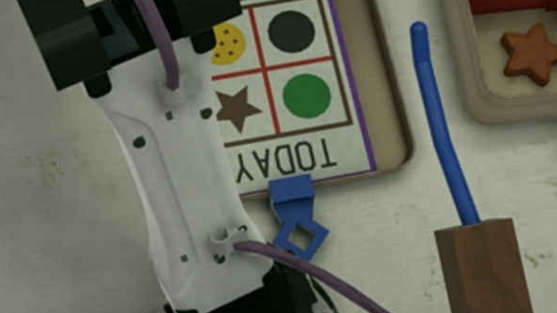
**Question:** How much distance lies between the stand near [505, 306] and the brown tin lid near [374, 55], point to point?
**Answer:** I get 0.447 m.

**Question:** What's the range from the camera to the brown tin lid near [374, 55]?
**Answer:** I'd estimate 0.720 m.

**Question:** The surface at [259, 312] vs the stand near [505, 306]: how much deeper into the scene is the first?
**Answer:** 0.261 m farther.

